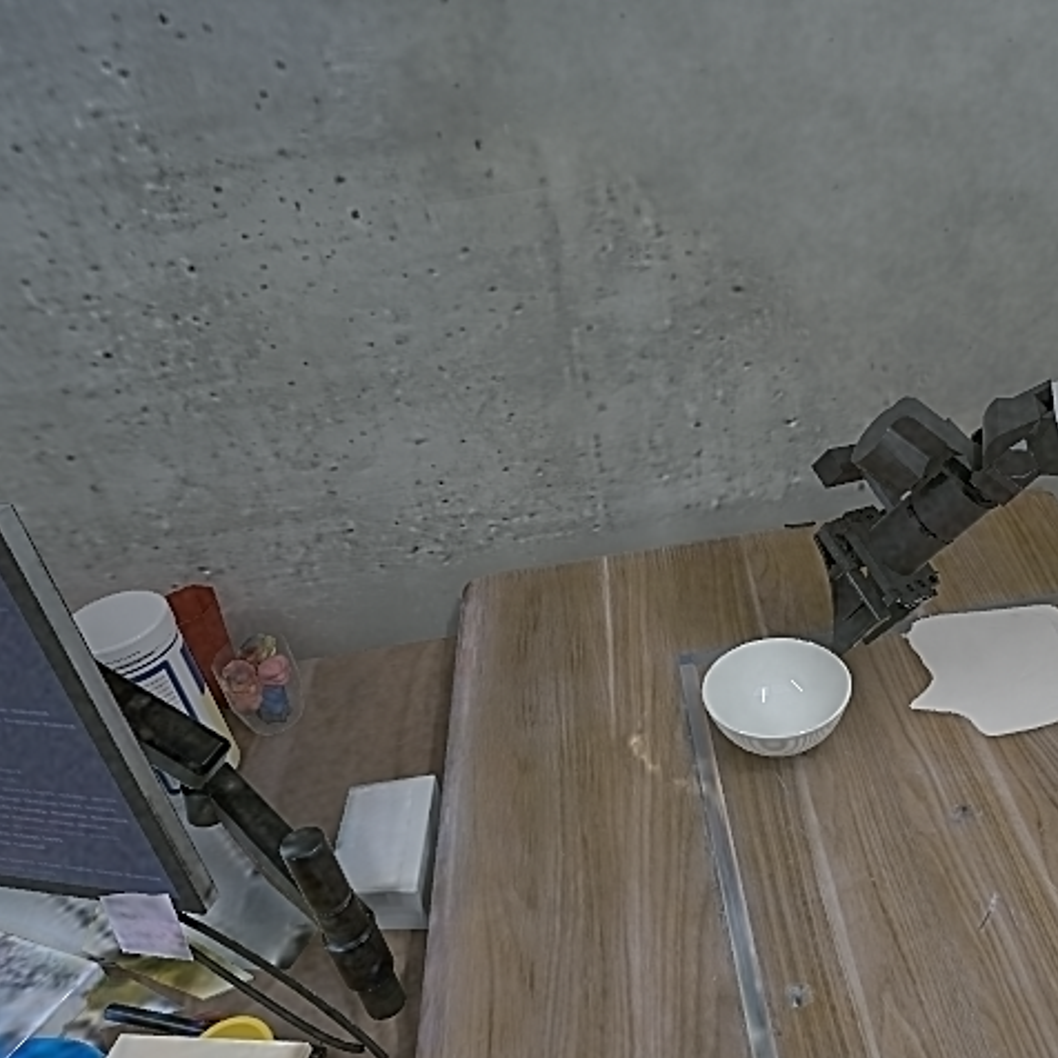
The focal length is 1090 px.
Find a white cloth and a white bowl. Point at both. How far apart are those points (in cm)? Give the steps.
White cloth: pixel (1025, 656), depth ≈ 111.5 cm
White bowl: pixel (772, 716), depth ≈ 108.0 cm
Difference in the image plane ≈ 26.8 cm
Depth difference = 111.5 - 108.0 = 3.5 cm
Distance = √(difference in the image plane² + depth difference²) = √(26.8² + 3.5²) = 27.0 cm
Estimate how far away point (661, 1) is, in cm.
101.8
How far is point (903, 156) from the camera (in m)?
1.120
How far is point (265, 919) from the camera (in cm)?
107.8
